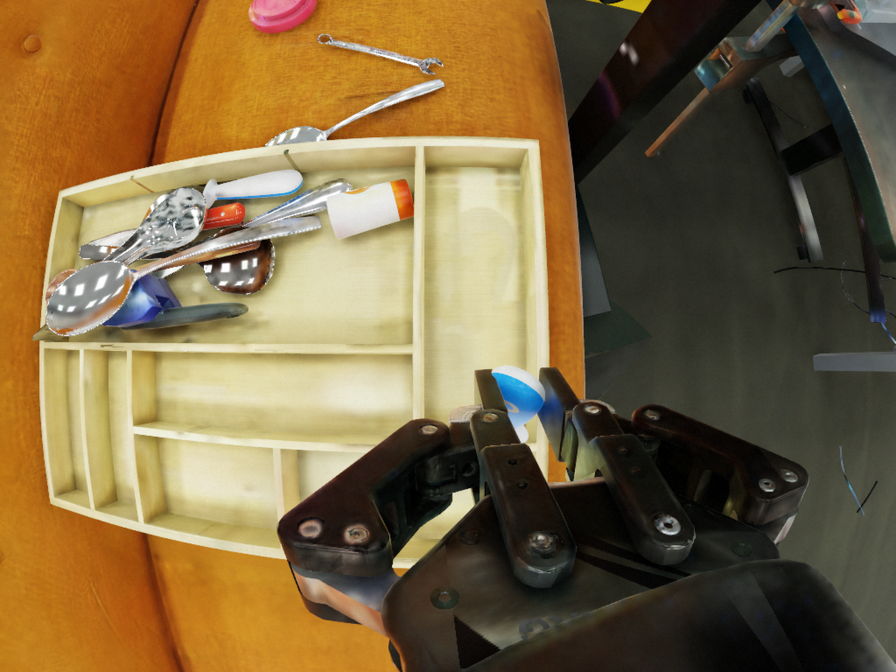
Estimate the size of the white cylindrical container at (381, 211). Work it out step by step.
Physical size ≈ 5.9 cm
Edge pixels: (330, 219), (411, 193)
Size in the image = √((411 - 330)² + (219 - 193)²) = 85 px
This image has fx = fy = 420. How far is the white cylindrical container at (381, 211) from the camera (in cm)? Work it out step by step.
Distance = focal length · physical size / size in the image = 420 · 5.9 / 85 = 29.2 cm
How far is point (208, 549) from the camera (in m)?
0.401
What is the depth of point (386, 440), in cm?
11.1
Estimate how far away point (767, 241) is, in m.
0.947
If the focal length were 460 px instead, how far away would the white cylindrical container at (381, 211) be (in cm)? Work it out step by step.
Distance = focal length · physical size / size in the image = 460 · 5.9 / 85 = 31.9 cm
